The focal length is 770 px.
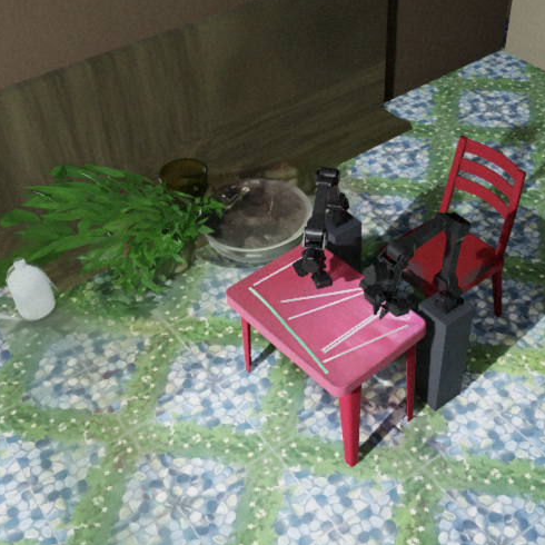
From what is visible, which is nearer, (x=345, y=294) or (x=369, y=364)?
(x=369, y=364)

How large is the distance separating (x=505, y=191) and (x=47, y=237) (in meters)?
1.927

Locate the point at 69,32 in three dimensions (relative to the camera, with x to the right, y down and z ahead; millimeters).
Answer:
(-845, -1001, 3290)

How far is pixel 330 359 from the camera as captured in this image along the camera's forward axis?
101.75 inches

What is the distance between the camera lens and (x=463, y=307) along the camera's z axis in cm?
272.1

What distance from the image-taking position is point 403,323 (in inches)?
105.64

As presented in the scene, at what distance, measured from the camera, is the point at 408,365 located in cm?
274.4

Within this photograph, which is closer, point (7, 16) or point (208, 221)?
point (7, 16)

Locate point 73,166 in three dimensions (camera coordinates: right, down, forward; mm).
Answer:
(-891, -477, 3536)

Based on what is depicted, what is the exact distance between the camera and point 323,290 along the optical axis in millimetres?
2828

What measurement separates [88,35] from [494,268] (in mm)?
1970

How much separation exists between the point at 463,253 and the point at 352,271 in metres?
0.554

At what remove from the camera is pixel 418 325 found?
105.14 inches

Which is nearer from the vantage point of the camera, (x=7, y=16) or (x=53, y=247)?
(x=7, y=16)

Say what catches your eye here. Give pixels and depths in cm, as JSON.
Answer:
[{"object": "leafy green plant", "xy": [139, 225], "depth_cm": 325.3}, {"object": "red chair", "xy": [468, 274], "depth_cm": 305.1}, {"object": "white container", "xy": [22, 281], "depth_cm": 339.4}]

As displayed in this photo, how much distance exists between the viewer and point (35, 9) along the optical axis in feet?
10.349

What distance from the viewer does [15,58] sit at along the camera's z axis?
3.215m

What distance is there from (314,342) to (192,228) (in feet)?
2.987
